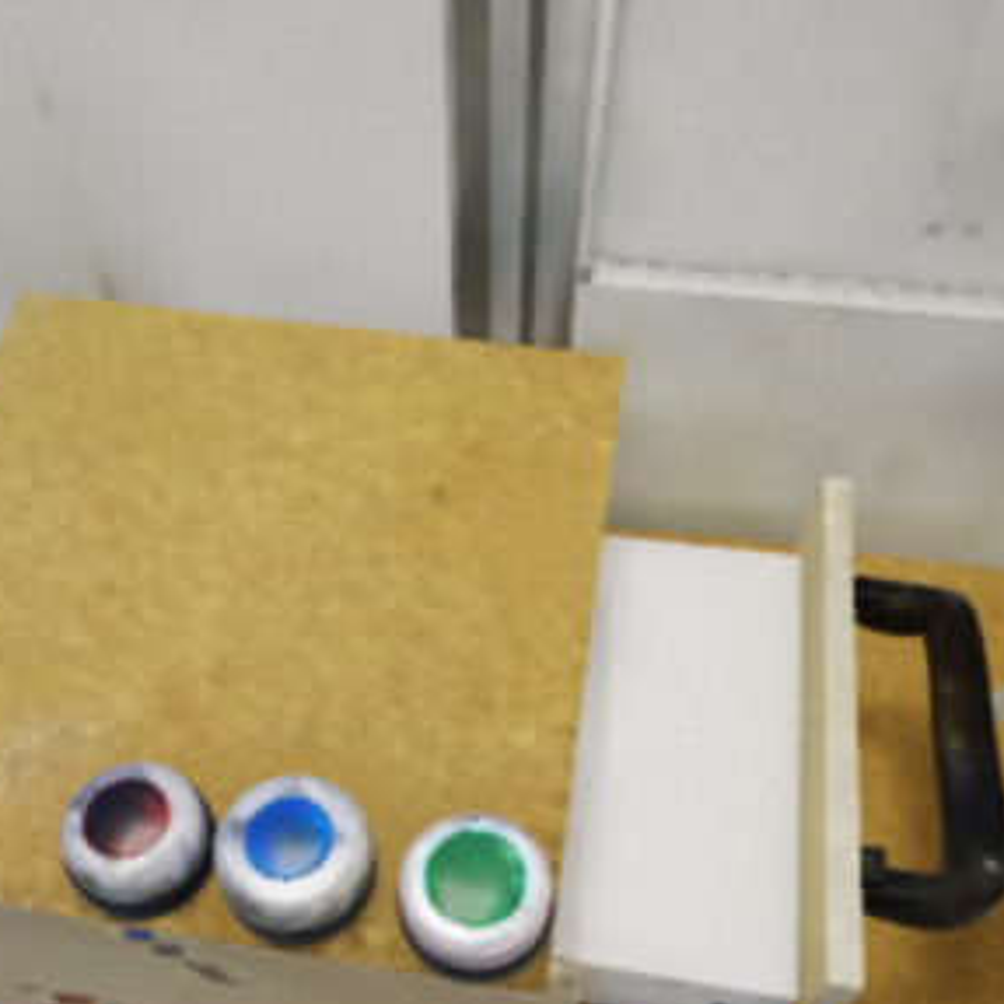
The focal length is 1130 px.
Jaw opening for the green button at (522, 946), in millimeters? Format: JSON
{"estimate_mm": 68}
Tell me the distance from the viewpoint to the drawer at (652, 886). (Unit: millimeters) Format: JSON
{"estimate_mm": 629}
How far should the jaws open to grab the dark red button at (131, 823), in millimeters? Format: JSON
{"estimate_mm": 38}
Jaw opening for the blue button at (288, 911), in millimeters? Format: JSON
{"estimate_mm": 69}
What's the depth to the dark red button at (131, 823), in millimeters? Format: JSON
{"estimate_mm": 500}
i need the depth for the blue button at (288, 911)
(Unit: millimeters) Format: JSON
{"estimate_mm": 477}
